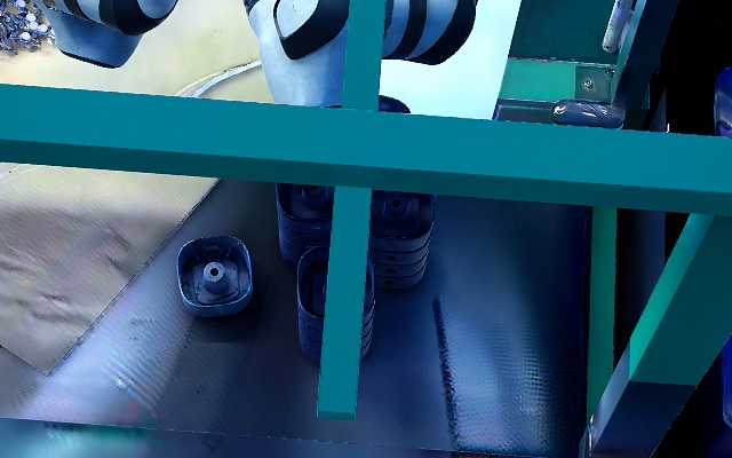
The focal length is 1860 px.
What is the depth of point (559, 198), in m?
1.24
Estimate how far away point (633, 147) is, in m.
1.22
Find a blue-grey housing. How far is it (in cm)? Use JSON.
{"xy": [216, 295], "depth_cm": 207.7}
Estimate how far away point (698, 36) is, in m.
3.03
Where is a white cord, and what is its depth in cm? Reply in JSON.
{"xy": [251, 65], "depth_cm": 215.9}
